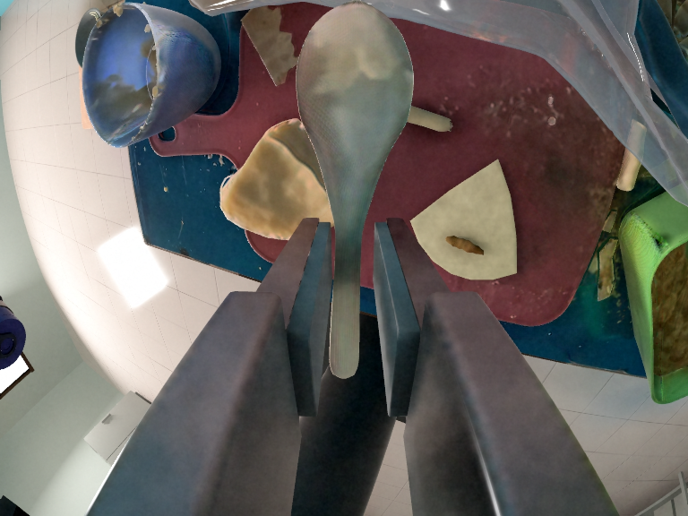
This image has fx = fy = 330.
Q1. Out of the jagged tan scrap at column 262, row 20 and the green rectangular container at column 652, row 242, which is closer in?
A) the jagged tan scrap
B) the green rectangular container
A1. B

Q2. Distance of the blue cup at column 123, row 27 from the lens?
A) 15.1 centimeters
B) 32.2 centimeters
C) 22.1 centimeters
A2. A

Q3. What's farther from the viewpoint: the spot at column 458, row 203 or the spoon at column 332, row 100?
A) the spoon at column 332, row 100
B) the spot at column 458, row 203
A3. B

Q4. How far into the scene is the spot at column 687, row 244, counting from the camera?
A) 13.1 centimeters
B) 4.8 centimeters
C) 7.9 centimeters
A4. A

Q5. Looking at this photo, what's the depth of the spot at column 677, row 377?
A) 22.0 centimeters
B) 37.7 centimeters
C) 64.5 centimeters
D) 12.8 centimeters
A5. D

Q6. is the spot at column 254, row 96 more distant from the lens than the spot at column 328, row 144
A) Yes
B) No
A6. A

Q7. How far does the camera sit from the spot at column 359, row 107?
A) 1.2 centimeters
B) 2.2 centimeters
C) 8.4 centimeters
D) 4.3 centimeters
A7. C

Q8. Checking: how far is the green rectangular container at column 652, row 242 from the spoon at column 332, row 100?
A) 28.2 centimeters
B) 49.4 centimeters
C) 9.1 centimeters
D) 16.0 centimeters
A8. D

